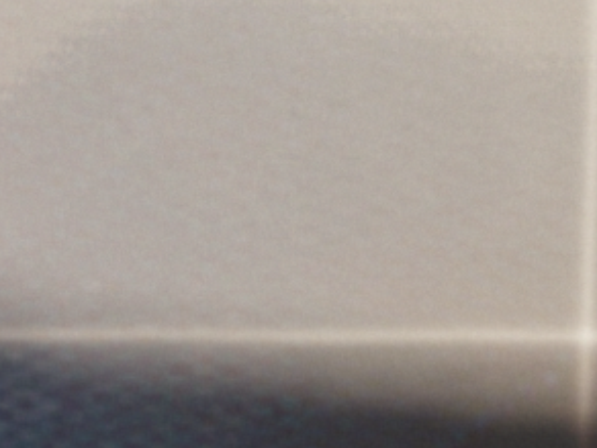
From where the picture was taken, point [285, 244] is about 7.3 centimetres away.
The depth of point [319, 314] is 7.3 centimetres.
The estimated distance from point [587, 117] to point [561, 5] is 0.5 centimetres.
